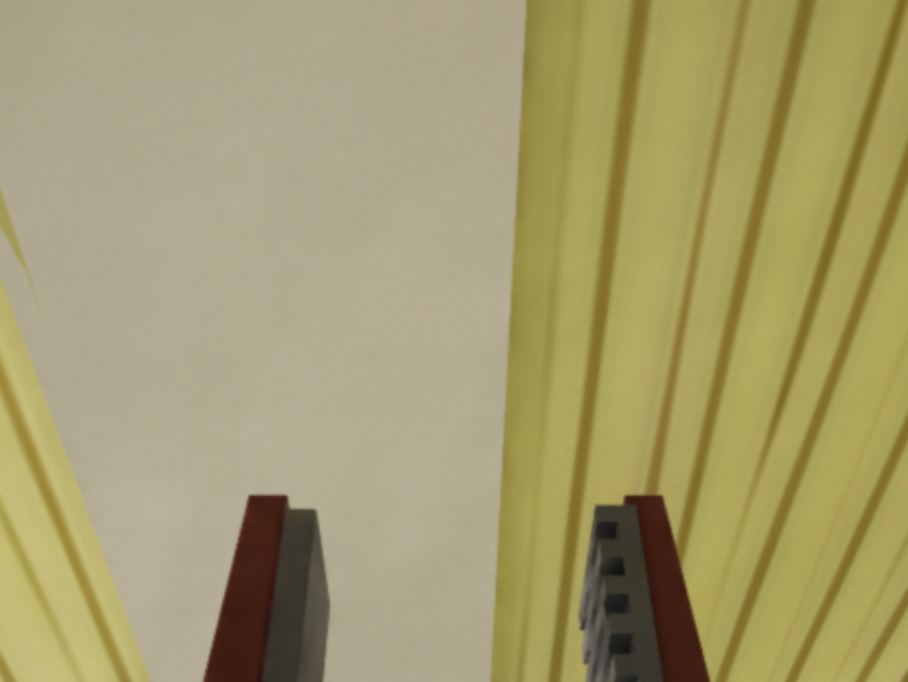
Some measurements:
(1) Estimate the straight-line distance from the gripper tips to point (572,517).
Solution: 15.3 centimetres
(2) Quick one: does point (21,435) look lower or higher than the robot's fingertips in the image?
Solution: Higher
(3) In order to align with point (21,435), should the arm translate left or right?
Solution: Left
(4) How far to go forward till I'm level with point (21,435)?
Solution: 7.5 centimetres
